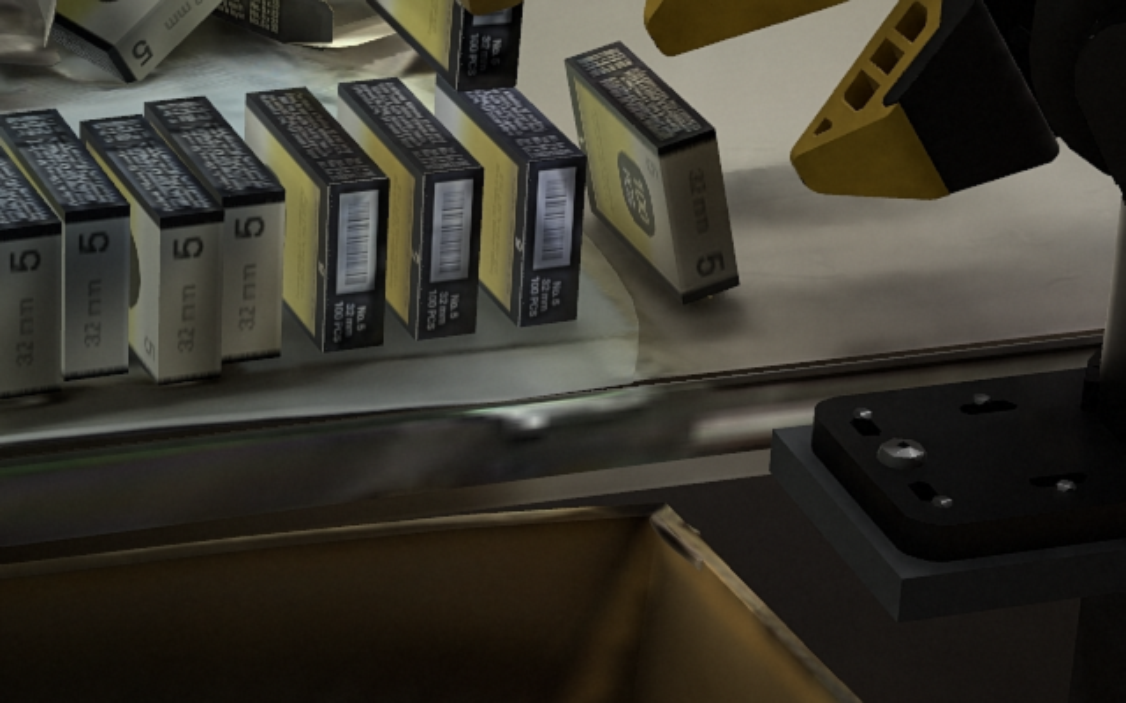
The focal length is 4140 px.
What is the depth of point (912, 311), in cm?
115.7
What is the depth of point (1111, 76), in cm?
97.1
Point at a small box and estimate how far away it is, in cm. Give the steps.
Pixel: (676, 183)
Endpoints: (632, 53), (675, 298)
Apparent size = sqrt((675 - 632)**2 + (298 - 53)**2) = 249 px
True size ~ 7.3 cm
Depth = focal length * true size / apparent size = 4140 * 7.3 / 249 = 121.4 cm
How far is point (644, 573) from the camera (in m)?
1.109
